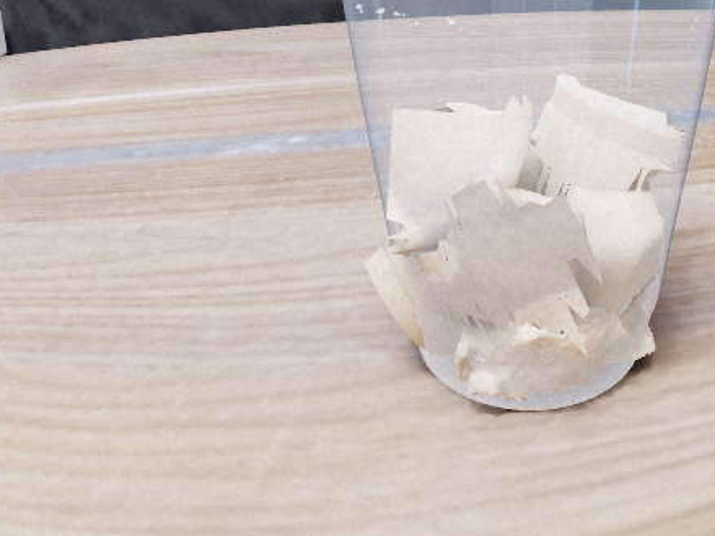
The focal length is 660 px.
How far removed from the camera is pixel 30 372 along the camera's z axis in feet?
0.597

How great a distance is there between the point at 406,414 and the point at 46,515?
0.091 metres

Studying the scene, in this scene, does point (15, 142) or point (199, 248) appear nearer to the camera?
point (199, 248)

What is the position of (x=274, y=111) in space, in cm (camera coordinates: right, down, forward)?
(-4.7, -8.3, 35.0)

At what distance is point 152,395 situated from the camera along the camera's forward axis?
17.2cm

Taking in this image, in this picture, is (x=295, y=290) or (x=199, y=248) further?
(x=199, y=248)

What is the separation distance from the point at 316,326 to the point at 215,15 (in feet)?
1.422

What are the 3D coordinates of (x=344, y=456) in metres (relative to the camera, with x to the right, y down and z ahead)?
(-0.004, 0.043, 0.148)

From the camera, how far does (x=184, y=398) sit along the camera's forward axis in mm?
170

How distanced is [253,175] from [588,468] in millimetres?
195

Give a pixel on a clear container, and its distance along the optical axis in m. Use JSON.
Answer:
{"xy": [481, 48], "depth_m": 0.097}

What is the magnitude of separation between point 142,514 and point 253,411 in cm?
4.0

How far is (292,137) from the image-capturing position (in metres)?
0.315

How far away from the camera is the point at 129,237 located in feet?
0.807

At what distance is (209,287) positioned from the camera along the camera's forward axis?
0.213 m

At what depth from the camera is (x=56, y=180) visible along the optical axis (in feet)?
0.981

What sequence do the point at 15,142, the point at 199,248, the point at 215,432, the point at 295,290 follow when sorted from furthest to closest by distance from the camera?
the point at 15,142, the point at 199,248, the point at 295,290, the point at 215,432

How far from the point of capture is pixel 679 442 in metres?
0.134
